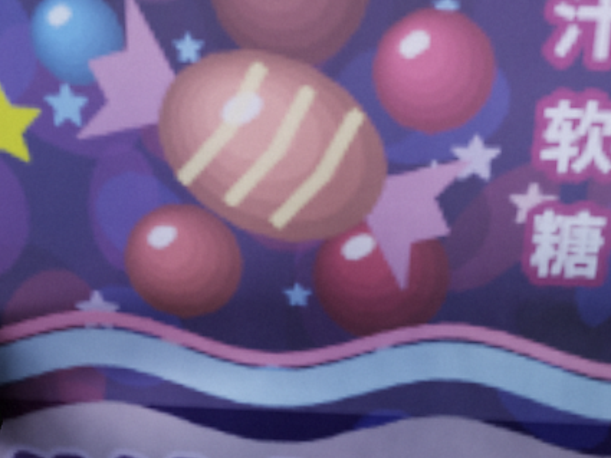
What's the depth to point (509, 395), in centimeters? 7.9 cm
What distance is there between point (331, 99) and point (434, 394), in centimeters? 3.8 cm
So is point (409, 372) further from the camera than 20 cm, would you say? No
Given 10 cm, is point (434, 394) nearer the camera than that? Yes
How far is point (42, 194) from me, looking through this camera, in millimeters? 79 mm
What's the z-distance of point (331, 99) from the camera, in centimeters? 7.2 cm
